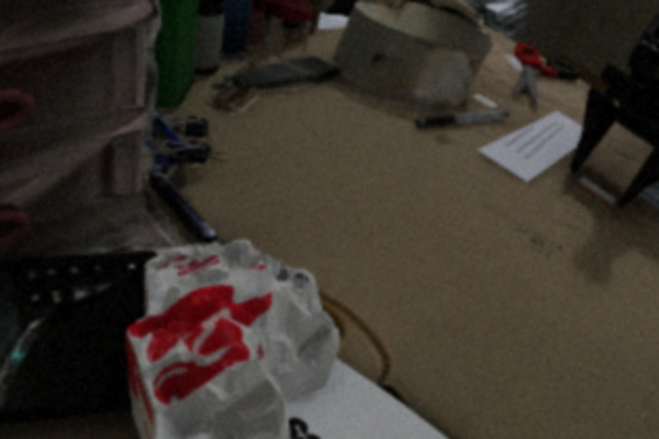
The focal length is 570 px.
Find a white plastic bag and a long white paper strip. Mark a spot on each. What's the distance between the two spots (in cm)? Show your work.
White plastic bag: pixel (224, 381), depth ≈ 18.6 cm
Long white paper strip: pixel (542, 141), depth ≈ 52.1 cm
Gap in the image plane ≈ 32.1 cm
Depth gap = 52.1 - 18.6 = 33.5 cm
Total distance = sqrt(gap in the image plane^2 + depth gap^2) = sqrt(32.1^2 + 33.5^2) = 46.4 cm
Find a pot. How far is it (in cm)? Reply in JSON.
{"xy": [421, 34], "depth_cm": 63.0}
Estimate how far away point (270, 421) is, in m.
0.191
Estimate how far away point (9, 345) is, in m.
0.235
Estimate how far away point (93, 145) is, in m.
0.304
